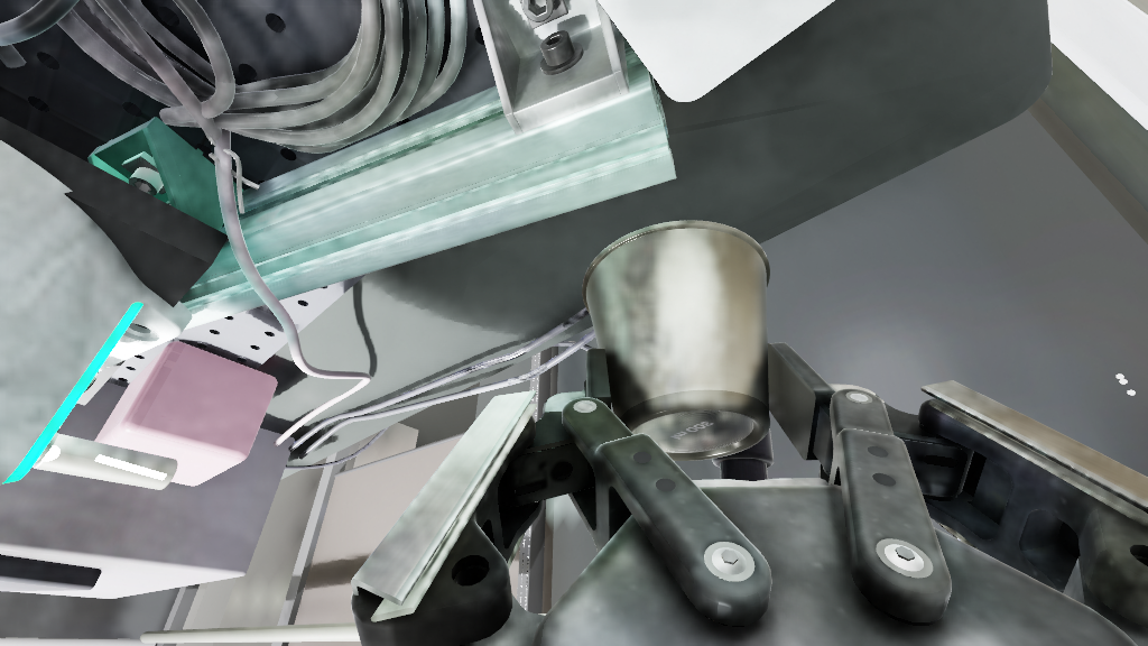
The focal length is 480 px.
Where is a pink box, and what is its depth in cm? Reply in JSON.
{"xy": [194, 411], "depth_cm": 32.0}
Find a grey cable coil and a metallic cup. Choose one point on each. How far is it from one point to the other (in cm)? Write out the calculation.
Grey cable coil: pixel (353, 90), depth ≈ 16.7 cm
Metallic cup: pixel (681, 381), depth ≈ 13.9 cm
Offset in the image plane ≈ 14.5 cm
Depth offset = 16.7 - 13.9 = 2.8 cm
Straight-line distance = sqrt(offset in the image plane^2 + depth offset^2) = sqrt(14.5^2 + 2.8^2) = 14.8 cm
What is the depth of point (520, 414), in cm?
11.4
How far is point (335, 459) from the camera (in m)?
1.681
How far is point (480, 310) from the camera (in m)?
0.318
